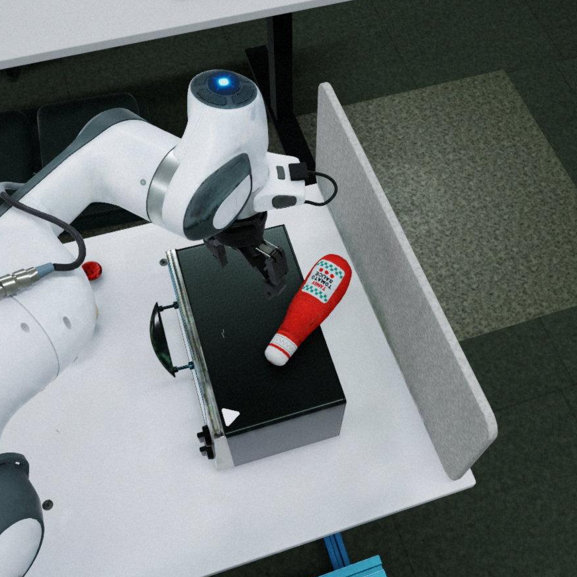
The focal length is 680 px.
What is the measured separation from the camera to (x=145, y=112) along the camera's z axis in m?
2.342

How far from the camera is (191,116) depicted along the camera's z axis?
2.363 ft

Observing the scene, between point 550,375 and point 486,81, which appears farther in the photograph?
point 486,81

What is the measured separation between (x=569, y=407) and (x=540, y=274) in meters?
0.452

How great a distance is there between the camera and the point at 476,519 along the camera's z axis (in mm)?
1782

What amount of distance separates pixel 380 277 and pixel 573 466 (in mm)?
970

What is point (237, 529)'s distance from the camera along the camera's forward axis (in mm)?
1229

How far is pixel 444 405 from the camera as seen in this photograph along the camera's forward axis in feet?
3.804

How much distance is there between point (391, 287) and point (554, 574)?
100.6cm

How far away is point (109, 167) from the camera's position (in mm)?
730

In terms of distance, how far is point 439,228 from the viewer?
7.367 feet

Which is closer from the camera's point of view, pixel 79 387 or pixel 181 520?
pixel 181 520

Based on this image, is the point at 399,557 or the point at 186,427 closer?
the point at 186,427

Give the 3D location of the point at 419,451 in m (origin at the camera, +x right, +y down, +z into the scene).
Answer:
(0.253, 0.316, 1.293)

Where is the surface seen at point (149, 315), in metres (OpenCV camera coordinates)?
(-0.288, 0.057, 1.447)

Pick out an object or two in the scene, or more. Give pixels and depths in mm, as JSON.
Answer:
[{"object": "red ketchup bottle", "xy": [330, 274], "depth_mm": 1164}]

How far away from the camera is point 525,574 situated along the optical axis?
1709 millimetres

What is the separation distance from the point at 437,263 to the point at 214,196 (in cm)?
156.6
